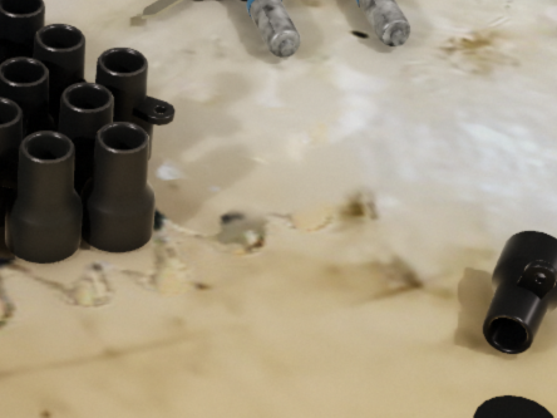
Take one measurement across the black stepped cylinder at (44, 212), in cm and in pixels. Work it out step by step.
True size: about 4.6 cm
Edges: (25, 138), (57, 262)
Size in the image = sqrt((57 - 25)^2 + (262 - 138)^2) = 128 px
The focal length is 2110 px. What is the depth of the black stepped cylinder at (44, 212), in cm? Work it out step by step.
Distance = focal length * true size / size in the image = 2110 * 4.6 / 128 = 75.8 cm
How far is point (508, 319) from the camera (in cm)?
73.7
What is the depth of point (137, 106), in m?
0.77
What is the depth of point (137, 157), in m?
0.73
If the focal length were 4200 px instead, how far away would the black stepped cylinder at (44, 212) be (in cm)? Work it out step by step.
Distance = focal length * true size / size in the image = 4200 * 4.6 / 128 = 150.9 cm
